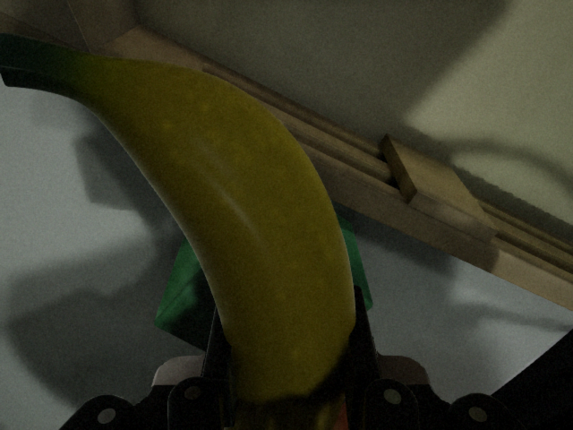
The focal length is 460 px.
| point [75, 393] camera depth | 25.5 centimetres. |
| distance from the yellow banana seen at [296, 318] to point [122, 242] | 12.2 centimetres. |
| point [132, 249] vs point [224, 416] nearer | Point [224, 416]. |
